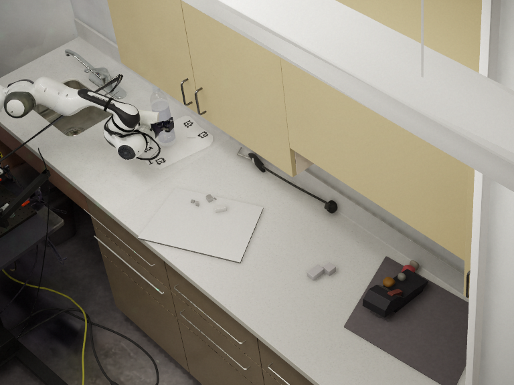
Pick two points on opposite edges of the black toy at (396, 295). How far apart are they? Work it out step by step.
True size ≈ 11.8 cm
Opposite edges: (384, 278), (404, 306)
Apparent size = sqrt((404 - 384)^2 + (306 - 278)^2) = 34 px
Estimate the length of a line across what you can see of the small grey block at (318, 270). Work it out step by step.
True size ≈ 10.6 cm
Opposite edges: (307, 274), (335, 266)
Apparent size = sqrt((335 - 307)^2 + (274 - 266)^2) = 29 px
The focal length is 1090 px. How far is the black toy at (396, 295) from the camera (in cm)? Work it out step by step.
Depth = focal length * true size / apparent size = 1090 * 11.8 / 34 = 378.3 cm
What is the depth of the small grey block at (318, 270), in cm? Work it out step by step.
Depth = focal length * true size / apparent size = 1090 * 10.6 / 29 = 398.4 cm
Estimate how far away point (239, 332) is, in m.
3.97
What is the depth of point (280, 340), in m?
3.75
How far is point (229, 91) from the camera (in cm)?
365.2
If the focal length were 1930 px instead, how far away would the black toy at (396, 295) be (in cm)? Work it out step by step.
Depth = focal length * true size / apparent size = 1930 * 11.8 / 34 = 669.8 cm
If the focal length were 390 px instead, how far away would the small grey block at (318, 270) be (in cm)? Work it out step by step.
Depth = focal length * true size / apparent size = 390 * 10.6 / 29 = 142.6 cm
